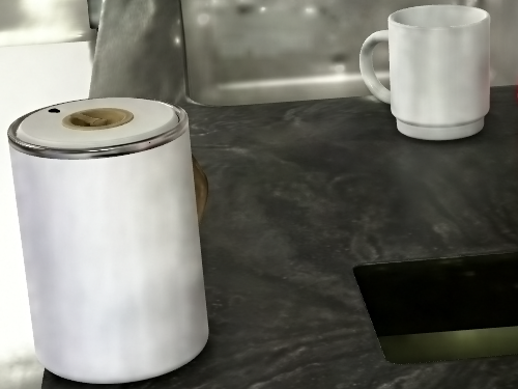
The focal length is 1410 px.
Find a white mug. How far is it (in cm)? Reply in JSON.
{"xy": [442, 88], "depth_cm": 107.0}
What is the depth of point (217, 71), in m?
1.719
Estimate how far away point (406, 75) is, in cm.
107.7
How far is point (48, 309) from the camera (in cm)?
73.2
